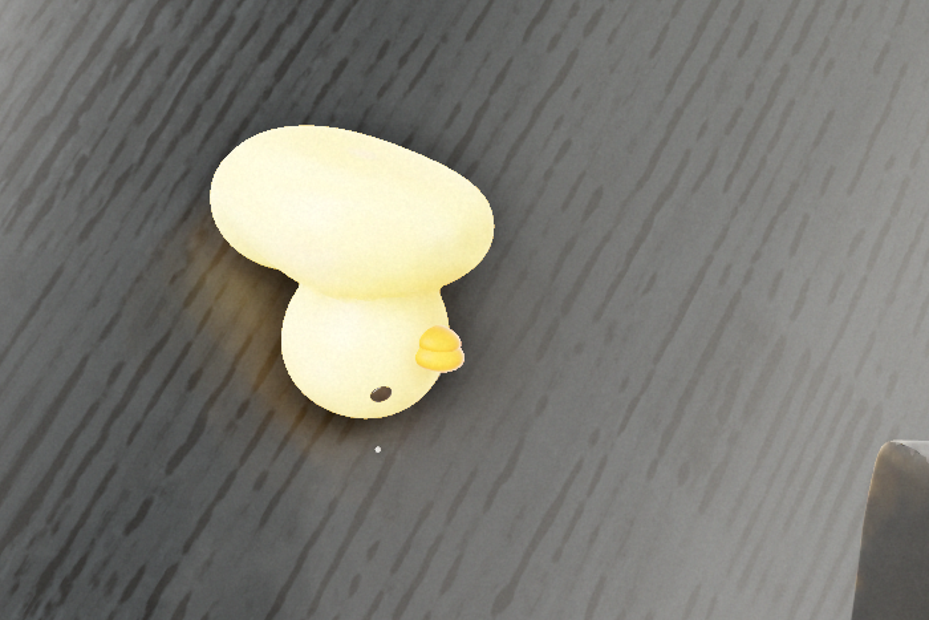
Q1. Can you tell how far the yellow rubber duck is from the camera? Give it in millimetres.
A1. Roughly 174 millimetres from the viewpoint.

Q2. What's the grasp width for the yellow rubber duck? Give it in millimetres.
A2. 34 millimetres wide.

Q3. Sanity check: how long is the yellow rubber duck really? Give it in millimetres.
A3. I make the yellow rubber duck about 48 millimetres.

